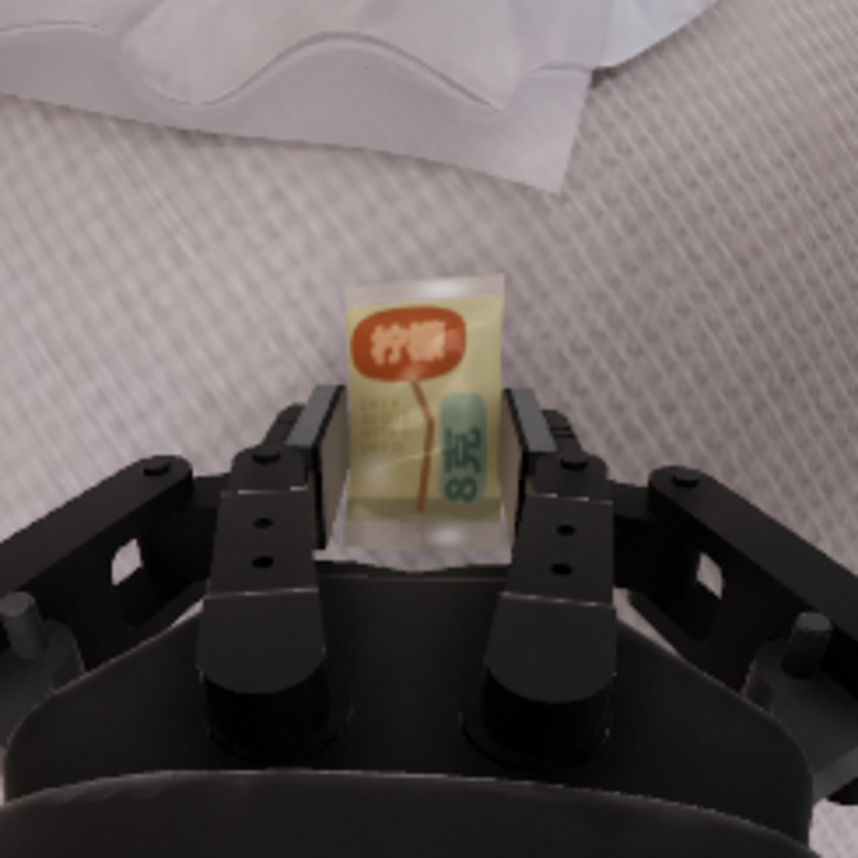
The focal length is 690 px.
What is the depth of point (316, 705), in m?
0.058
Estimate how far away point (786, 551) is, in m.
0.087
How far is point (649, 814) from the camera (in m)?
0.027
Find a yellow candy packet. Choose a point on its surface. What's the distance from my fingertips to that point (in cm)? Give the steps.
Where the fingertips would meet: at (423, 436), depth ≈ 15.4 cm
Yellow candy packet: at (425, 365), depth ≈ 15.8 cm
Ahead = object depth − fingertip depth = 15.8 − 15.4 = 0.4 cm
Right of the fingertips ≈ 0.1 cm
Down from the fingertips ≈ -1.6 cm
Straight-line distance = √(ahead² + right² + down²) = √(0.4² + 0.1² + (-1.6)²) = 1.7 cm
